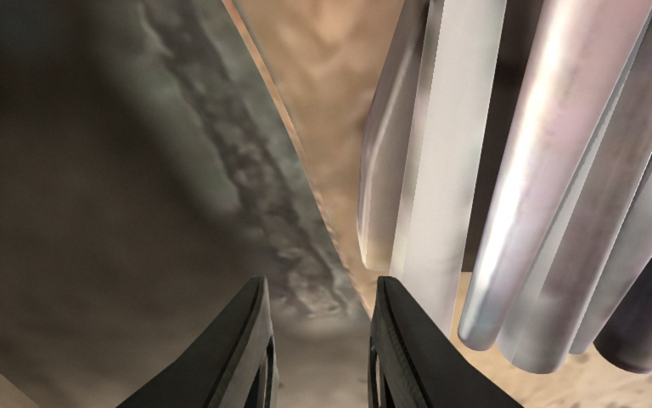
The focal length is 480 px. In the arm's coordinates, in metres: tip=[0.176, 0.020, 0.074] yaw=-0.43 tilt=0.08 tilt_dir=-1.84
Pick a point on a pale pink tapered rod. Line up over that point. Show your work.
Pale pink tapered rod: pixel (516, 218)
Where the gripper would land: (317, 146)
Offset right in the picture ≈ 0.054 m
Offset up in the picture ≈ -0.004 m
Picture right, in the arm's axes = (cos(yaw), sin(yaw)) = (cos(-0.43), sin(-0.43)) = (0.909, -0.417)
Picture up, in the arm's axes = (-sin(yaw), cos(yaw)) = (0.417, 0.909)
Move = offset right × picture right + offset up × picture up = 0.054 × (0.909, -0.417) + (-0.004) × (0.417, 0.909) = (0.047, -0.026) m
New position = tip + move = (0.176, 0.020) + (0.047, -0.026) = (0.223, -0.006) m
Distance to move = √(0.047² + (-0.026)²) = 0.054 m
Lined up already (within 0.02 m)? 0.054 ≥ 0.02, so no
